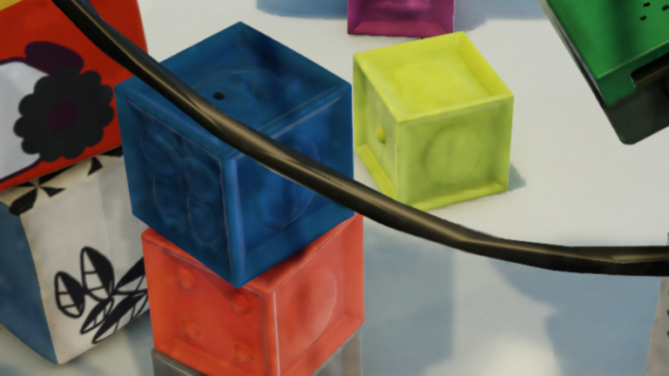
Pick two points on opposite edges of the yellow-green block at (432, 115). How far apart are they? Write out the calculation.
True size: about 7.6 cm
Edges: (417, 40), (450, 205)
Size in pixels = sqrt((450 - 417)^2 + (205 - 40)^2) = 168 px
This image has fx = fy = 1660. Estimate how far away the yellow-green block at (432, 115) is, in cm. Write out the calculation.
Depth = focal length * true size / size in pixels = 1660 * 7.6 / 168 = 75.1 cm
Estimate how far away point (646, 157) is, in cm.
75.8
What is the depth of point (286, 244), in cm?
54.1
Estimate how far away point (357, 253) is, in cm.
57.3
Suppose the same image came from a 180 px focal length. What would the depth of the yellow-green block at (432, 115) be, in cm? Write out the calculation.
Depth = focal length * true size / size in pixels = 180 * 7.6 / 168 = 8.1 cm
